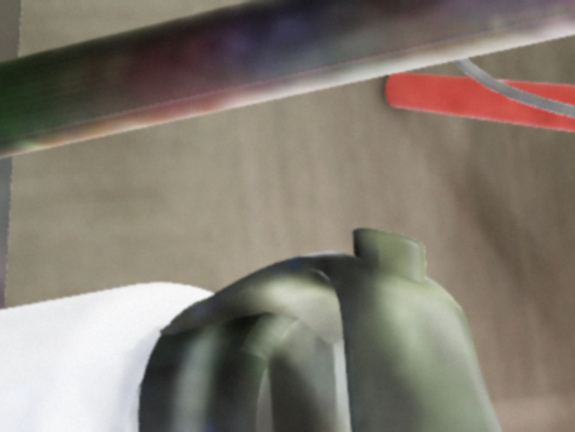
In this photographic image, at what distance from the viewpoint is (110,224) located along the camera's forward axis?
2155 millimetres

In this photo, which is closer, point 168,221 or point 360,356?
point 360,356

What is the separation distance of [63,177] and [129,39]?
4.202 feet

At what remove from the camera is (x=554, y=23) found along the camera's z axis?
75.9 cm

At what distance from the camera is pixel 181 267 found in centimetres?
219.8

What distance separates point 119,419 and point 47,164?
144.0 centimetres

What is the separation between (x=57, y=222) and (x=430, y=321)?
146.5 centimetres

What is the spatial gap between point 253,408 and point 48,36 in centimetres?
148.4

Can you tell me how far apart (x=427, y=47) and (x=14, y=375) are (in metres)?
0.149

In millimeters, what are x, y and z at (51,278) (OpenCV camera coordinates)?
(-160, 42, 2111)

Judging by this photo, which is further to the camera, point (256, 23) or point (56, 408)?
point (256, 23)

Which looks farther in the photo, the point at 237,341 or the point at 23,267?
the point at 23,267

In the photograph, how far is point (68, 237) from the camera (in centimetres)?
212.6

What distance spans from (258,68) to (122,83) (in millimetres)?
49

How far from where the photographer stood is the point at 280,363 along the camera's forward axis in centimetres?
68.0

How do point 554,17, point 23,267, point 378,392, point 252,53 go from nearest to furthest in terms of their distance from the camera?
point 378,392, point 554,17, point 252,53, point 23,267

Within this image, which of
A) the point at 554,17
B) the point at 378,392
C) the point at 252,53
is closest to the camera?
the point at 378,392

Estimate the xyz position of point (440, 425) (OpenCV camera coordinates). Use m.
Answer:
(0.033, 0.045, 0.667)

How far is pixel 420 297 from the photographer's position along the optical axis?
26.38 inches

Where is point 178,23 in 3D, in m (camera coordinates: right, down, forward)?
(-0.030, -0.052, 0.845)

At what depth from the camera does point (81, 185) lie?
214.2cm

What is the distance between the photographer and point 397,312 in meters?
0.667

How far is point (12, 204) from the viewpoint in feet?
6.874
